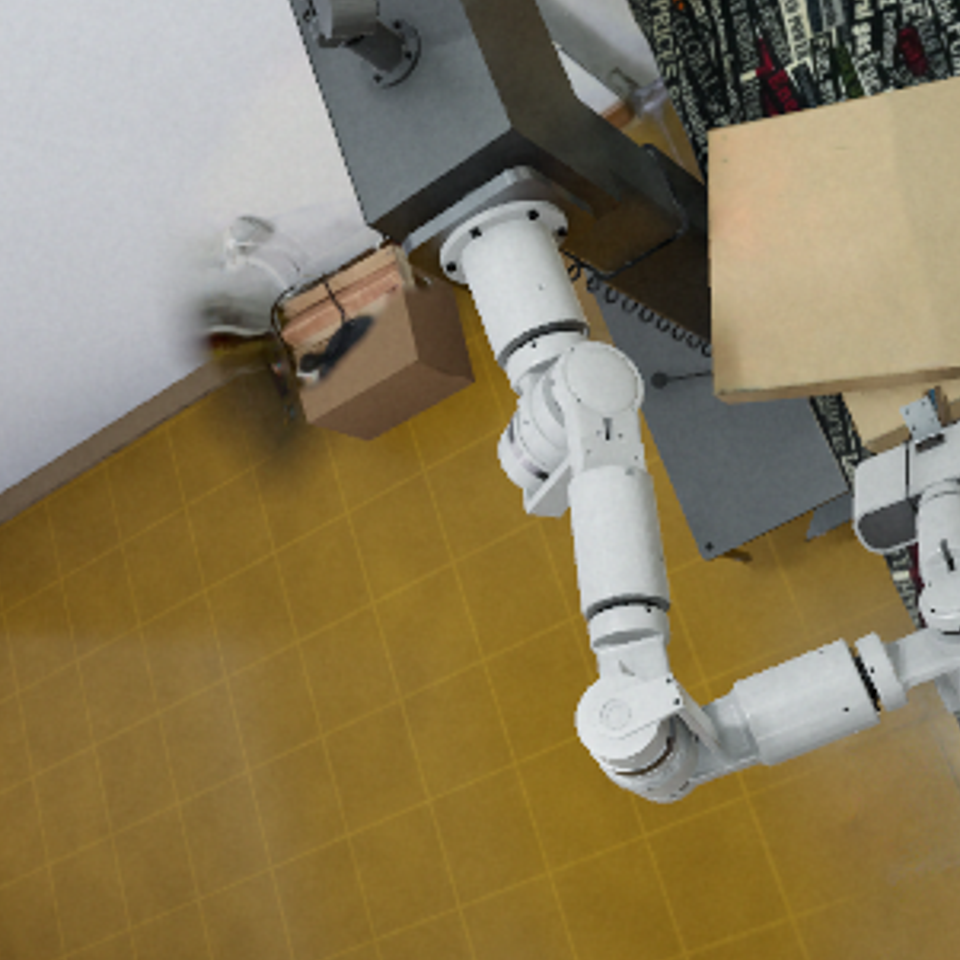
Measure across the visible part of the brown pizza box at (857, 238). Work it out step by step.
True size ≈ 32.1 cm
Edge pixels: (845, 102), (872, 389)
Size in pixels = sqrt((872 - 845)^2 + (389 - 102)^2) = 288 px
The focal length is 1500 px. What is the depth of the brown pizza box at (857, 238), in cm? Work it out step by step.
Depth = focal length * true size / size in pixels = 1500 * 32.1 / 288 = 167.2 cm
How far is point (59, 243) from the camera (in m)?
2.834
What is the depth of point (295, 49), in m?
2.528
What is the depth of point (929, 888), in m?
2.367
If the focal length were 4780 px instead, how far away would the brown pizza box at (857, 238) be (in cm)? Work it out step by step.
Depth = focal length * true size / size in pixels = 4780 * 32.1 / 288 = 532.8 cm
